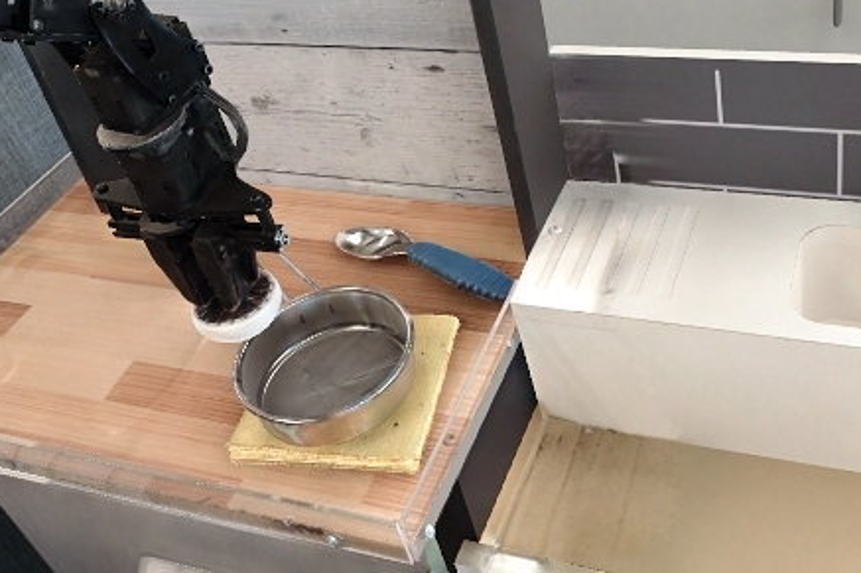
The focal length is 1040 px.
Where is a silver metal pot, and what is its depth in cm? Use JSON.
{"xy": [330, 337], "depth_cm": 59.4}
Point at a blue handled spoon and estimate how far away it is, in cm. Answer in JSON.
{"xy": [444, 262], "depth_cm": 61.6}
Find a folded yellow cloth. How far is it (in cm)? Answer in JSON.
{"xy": [261, 447], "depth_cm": 53.3}
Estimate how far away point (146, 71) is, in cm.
43.4
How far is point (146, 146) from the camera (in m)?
0.447
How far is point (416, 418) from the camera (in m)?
0.537
